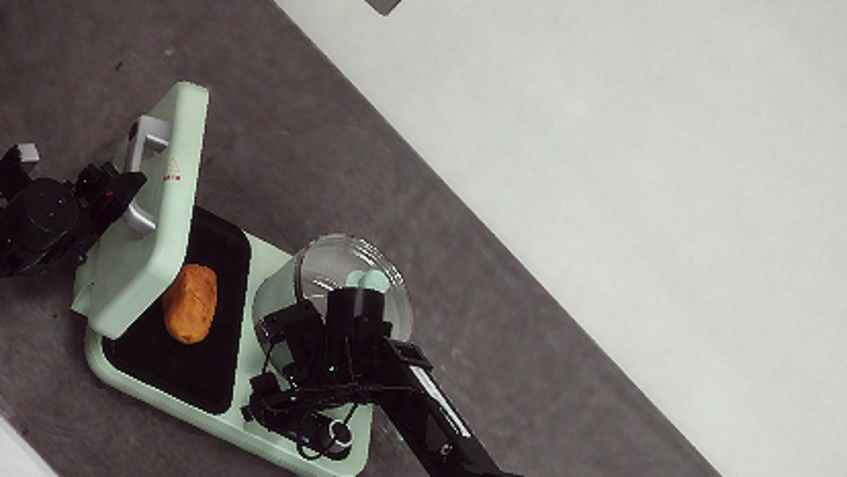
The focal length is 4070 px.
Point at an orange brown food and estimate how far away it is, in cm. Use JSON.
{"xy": [195, 287], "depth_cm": 442.5}
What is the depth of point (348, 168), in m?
4.809
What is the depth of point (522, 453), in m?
4.785
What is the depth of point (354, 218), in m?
4.780
